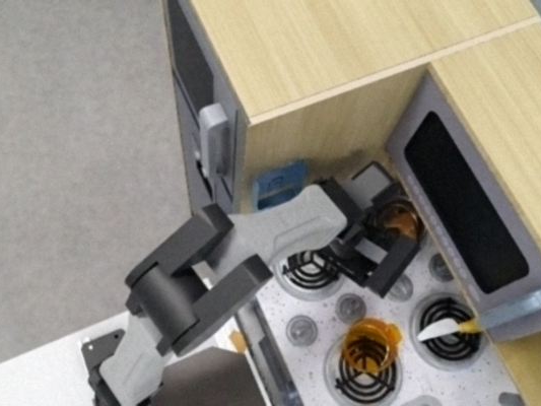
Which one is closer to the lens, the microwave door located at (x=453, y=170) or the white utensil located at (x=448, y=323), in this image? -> microwave door
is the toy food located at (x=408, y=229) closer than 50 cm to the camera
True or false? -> false
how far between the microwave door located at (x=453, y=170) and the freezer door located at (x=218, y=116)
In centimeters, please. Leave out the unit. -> 29.4
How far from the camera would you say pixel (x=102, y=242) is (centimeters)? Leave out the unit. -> 162.5
